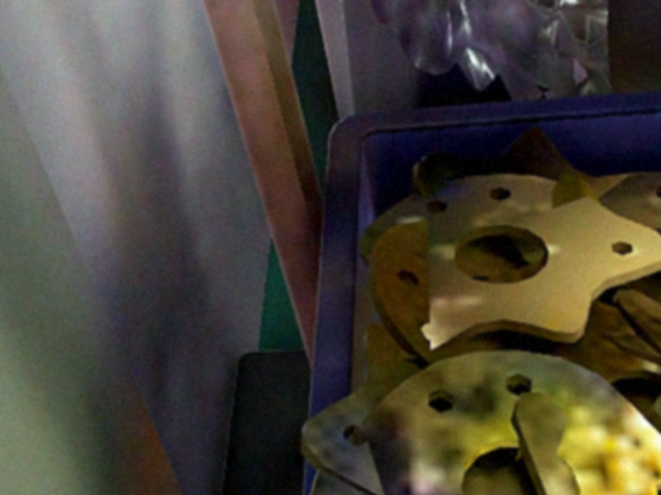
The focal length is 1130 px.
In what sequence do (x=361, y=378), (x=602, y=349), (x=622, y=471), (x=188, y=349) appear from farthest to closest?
(x=188, y=349) > (x=361, y=378) > (x=602, y=349) > (x=622, y=471)

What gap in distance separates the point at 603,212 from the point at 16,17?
0.317 feet

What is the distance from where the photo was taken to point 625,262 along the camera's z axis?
0.174 m

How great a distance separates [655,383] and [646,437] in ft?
0.070

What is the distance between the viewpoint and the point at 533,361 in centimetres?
15.8

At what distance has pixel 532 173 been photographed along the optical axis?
0.659 ft

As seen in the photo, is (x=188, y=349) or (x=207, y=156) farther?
(x=207, y=156)

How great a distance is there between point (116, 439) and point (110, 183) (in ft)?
0.151

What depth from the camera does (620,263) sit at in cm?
17.4

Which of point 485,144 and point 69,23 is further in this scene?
point 485,144

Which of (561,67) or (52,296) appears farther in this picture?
(561,67)

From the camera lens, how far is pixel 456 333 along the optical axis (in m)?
0.165

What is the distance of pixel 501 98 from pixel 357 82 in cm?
3.1

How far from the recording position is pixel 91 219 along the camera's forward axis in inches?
7.27

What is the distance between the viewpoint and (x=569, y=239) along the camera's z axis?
0.180 metres

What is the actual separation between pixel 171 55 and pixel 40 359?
110 millimetres

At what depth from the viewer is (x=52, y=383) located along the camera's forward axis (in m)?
0.151

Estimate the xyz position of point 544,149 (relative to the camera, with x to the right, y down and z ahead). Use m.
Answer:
(0.038, -0.018, 0.203)

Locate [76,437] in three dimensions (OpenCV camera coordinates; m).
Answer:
(-0.036, 0.027, 0.158)

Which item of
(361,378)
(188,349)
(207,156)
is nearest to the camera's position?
(361,378)

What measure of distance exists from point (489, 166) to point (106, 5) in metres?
0.073

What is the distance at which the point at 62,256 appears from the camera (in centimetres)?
15.7

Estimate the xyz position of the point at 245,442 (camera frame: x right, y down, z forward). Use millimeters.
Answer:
(-20, 46, 262)
